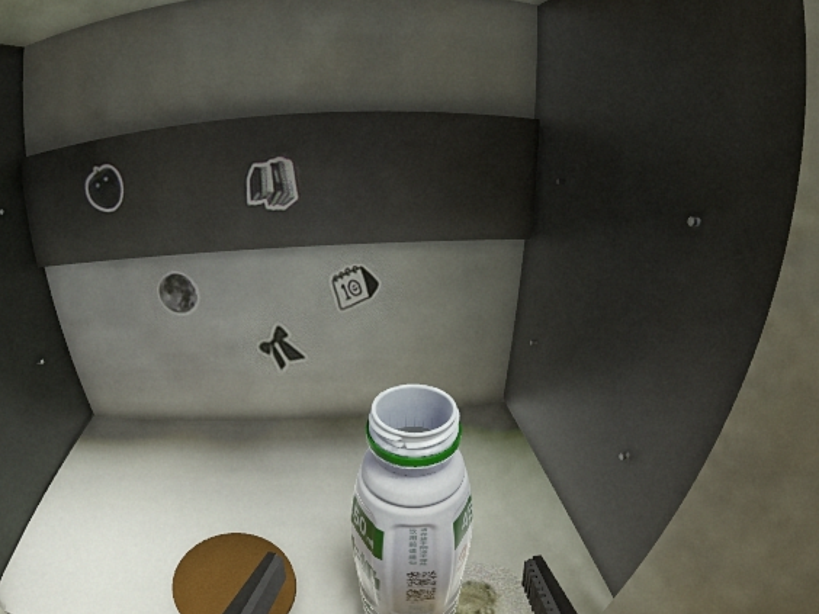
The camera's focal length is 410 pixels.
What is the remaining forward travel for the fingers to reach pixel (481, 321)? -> 28.2 cm.
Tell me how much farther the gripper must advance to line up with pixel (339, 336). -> 26.1 cm.
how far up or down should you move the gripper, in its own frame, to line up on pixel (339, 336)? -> Up by 7.9 cm.
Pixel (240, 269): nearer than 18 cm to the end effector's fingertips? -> No.
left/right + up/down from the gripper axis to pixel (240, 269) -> Left by 15.5 cm, up by 14.0 cm.
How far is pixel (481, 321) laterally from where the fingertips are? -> Right by 7.1 cm.
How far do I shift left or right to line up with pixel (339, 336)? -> Left by 7.1 cm.
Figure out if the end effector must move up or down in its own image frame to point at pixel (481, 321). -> Up.
